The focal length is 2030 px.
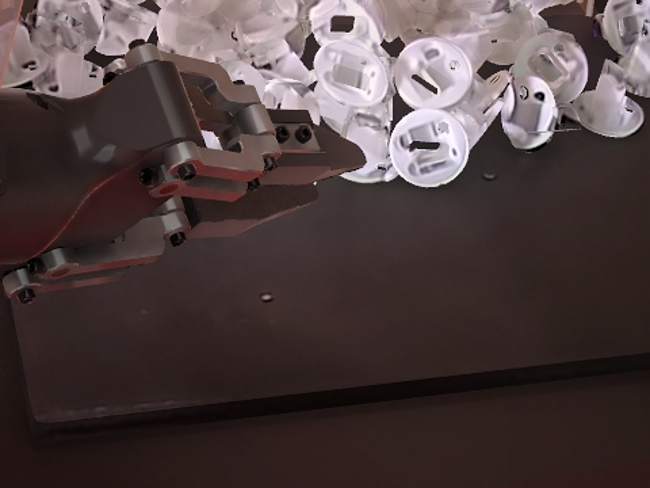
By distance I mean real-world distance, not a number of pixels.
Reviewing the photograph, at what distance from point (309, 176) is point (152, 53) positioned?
87 mm

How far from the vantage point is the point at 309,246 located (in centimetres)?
81.2

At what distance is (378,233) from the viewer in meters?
0.82

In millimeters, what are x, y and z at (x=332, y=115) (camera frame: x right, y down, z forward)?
(3, -54, 860)

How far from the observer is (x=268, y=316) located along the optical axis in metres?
0.78

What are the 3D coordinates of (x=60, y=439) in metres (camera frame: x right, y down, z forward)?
(-0.094, 0.069, 0.721)

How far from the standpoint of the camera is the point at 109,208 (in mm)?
585

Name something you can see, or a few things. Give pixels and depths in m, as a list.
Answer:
- white cap (343, 72): 0.850 m

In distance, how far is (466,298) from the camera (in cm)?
80.1

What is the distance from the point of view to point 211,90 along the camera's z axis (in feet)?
1.94

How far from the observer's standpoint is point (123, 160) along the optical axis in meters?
0.56

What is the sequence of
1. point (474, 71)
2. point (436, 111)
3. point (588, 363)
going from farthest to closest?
1. point (474, 71)
2. point (436, 111)
3. point (588, 363)

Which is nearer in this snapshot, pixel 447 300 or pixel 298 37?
pixel 447 300

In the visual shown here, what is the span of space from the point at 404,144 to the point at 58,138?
1.033 feet

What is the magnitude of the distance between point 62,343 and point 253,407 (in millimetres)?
74

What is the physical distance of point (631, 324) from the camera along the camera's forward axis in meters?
0.80

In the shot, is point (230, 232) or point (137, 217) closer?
point (137, 217)

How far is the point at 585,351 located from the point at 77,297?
19.6 cm
